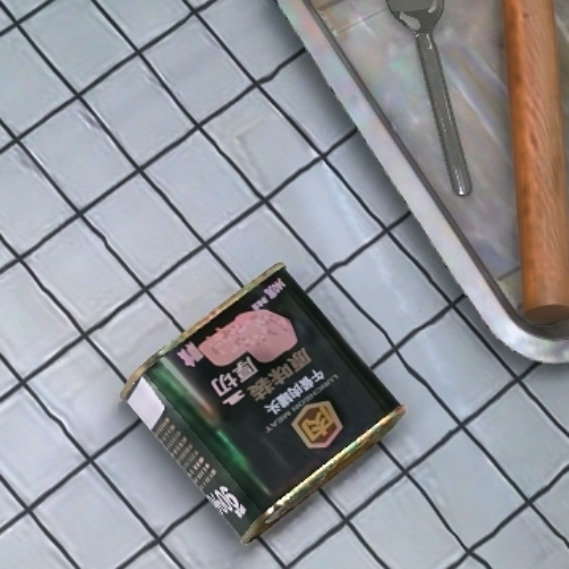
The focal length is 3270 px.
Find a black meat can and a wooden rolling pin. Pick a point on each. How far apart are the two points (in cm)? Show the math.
Black meat can: pixel (302, 392), depth ≈ 145.5 cm
Wooden rolling pin: pixel (519, 27), depth ≈ 157.6 cm
Offset across the image ≈ 20.3 cm
Depth offset = 157.6 - 145.5 = 12.1 cm
Distance = √(offset across the image² + depth offset²) = √(20.3² + 12.1²) = 23.6 cm
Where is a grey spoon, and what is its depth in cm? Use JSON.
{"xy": [419, 26], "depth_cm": 158.3}
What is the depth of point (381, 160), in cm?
154.1
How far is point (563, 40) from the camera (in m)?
1.60
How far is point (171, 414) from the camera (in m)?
1.45
